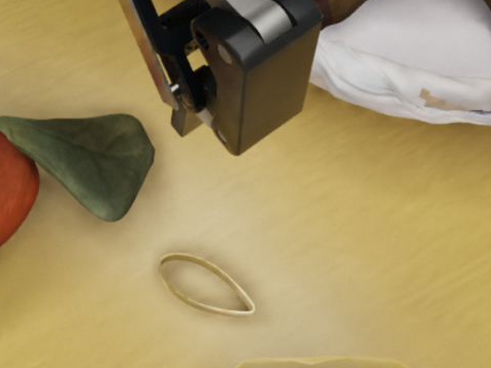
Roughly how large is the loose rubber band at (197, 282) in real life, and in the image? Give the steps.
Real size ≈ 5.4 cm
Edge pixels: (158, 263), (254, 311)
Size in pixels = √((254 − 158)² + (311 − 263)²) = 107 px
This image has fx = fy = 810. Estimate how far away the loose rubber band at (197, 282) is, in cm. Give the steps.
Depth = focal length × real size ÷ size in pixels = 810 × 5.4 ÷ 107 = 40.9 cm
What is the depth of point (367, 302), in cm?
41.8
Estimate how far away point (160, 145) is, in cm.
43.6
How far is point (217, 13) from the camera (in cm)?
20.7
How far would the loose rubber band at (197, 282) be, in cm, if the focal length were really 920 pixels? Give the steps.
Depth = focal length × real size ÷ size in pixels = 920 × 5.4 ÷ 107 = 46.4 cm
